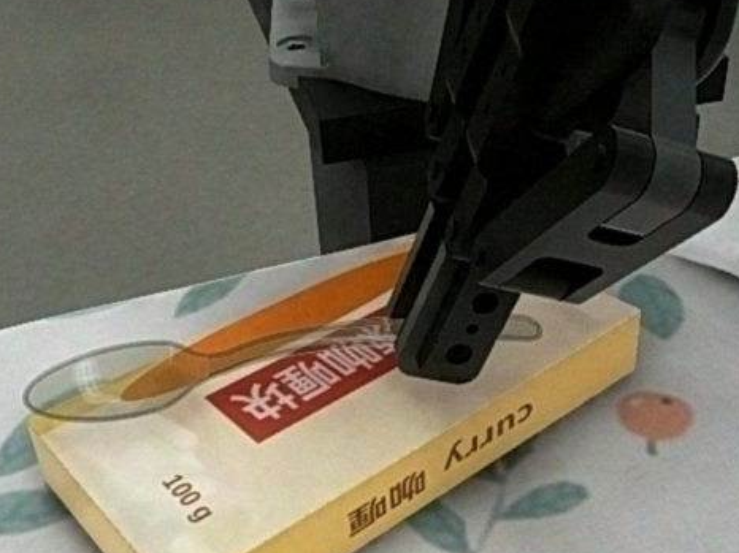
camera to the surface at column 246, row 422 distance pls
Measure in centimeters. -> It's about 28.4 centimeters away.
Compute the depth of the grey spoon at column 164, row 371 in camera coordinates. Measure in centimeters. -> I'd estimate 29.5 centimeters.
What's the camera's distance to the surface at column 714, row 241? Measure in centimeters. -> It's 36.7 centimeters away.
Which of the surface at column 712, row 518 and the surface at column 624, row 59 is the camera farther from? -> The surface at column 712, row 518 is more distant.
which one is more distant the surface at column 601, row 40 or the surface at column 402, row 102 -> That's the surface at column 402, row 102.
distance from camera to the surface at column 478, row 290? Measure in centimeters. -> The camera is 26.0 centimeters from the surface at column 478, row 290.
